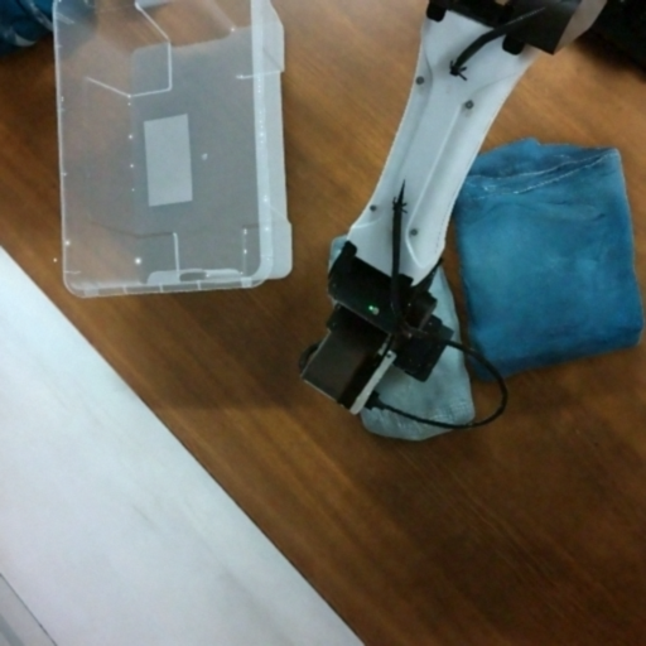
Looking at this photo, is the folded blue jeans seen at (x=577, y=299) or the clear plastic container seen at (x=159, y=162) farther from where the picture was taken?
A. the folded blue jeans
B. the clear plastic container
B
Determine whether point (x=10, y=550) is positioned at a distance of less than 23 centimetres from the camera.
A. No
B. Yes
A
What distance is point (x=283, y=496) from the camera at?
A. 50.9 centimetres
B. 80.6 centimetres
B
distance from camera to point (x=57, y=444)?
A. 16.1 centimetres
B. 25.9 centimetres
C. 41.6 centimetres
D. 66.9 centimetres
D
